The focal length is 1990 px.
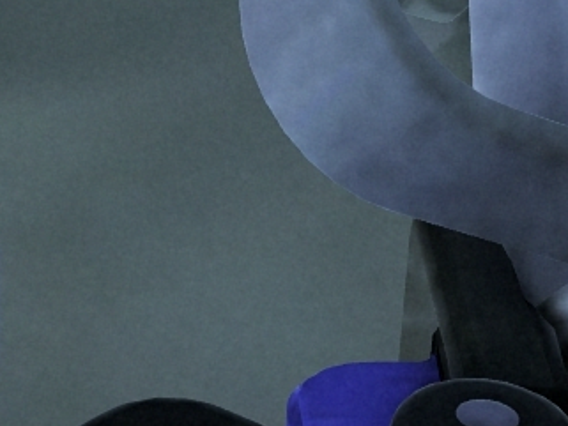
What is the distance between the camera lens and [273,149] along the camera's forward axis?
27.99 inches

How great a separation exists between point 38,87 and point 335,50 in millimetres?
554

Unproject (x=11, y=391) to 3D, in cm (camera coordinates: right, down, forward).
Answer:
(-8.7, 5.7, 63.2)

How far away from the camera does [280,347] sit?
26.91 inches

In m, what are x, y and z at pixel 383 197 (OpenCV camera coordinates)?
(0.007, -0.001, 0.137)

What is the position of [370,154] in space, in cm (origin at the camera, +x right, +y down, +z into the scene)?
(0.6, -0.4, 13.3)

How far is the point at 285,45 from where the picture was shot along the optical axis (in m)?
0.133

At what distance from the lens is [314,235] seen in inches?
27.79

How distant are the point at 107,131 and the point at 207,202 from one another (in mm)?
43

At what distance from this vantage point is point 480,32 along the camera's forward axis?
6.74 inches

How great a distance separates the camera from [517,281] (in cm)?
15.3

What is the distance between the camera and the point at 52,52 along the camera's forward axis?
2.241ft

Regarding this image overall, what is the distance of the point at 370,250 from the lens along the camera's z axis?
71.5cm

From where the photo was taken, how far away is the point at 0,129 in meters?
0.663
